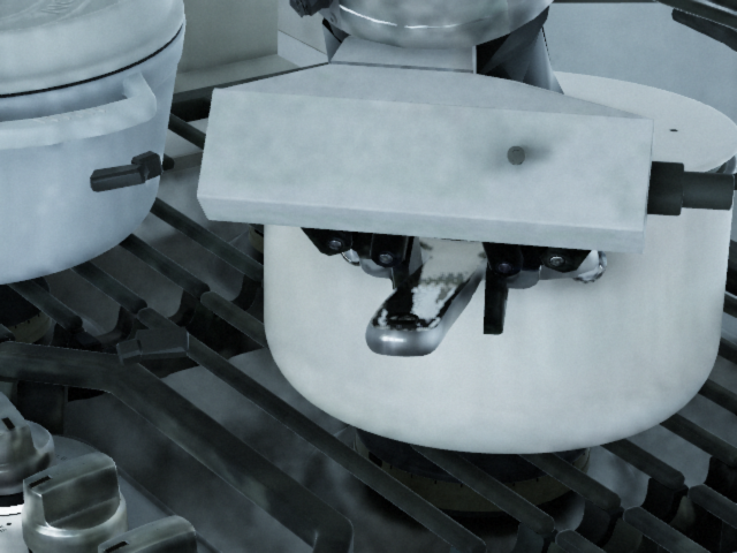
Prompt: Distance of the hob grate located at (177, 415) relative to the spot at (103, 57) in cm? Reply in plain English.
Response: A straight line from the spot at (103, 57) to the hob grate located at (177, 415) would be 18.6 cm long.

Prompt: For this photo, is the hob grate located at (177, 415) or the spot at (196, 207) closer to the camera? Reply in plain English.
Response: Between the hob grate located at (177, 415) and the spot at (196, 207), the one more in the foreground is the hob grate located at (177, 415).

Prompt: From where this photo was taken, how far away is the spot at (290, 351) in cm? Reply in plain English.
Response: By my estimate, the spot at (290, 351) is 100.7 cm from the camera.

Prompt: How much distance separates the camera from the spot at (103, 57) in cm? Reply in plain English.
Response: The range from the camera to the spot at (103, 57) is 113.5 cm.

